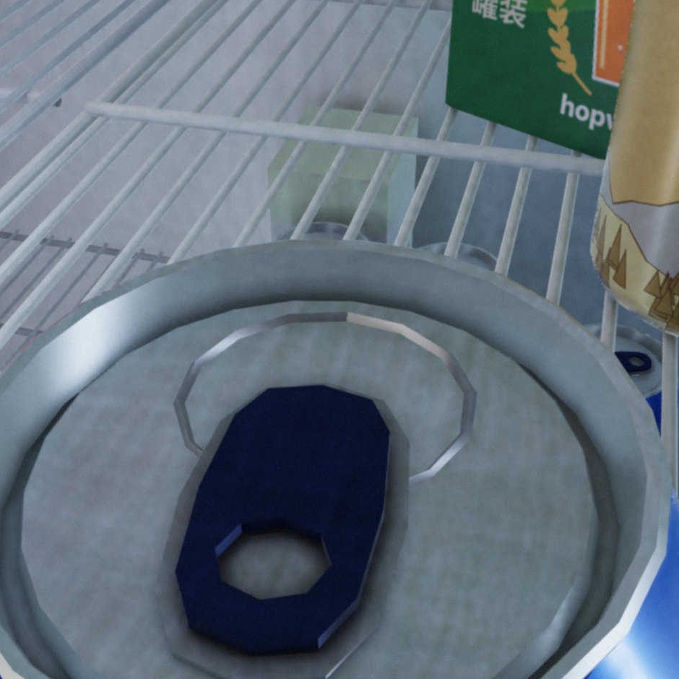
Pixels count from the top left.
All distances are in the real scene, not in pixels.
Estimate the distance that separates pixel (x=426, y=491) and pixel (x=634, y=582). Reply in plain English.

approx 0.017 meters

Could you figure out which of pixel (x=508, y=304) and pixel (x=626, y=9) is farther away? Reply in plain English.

Farther: pixel (x=626, y=9)

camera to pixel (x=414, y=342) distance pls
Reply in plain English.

I'd say 0.089 meters.

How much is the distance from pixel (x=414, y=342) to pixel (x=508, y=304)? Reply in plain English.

About 0.009 meters.

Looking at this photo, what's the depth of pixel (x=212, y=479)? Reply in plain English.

Its depth is about 0.074 meters.

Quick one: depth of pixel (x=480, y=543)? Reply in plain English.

Depth: 0.071 meters.

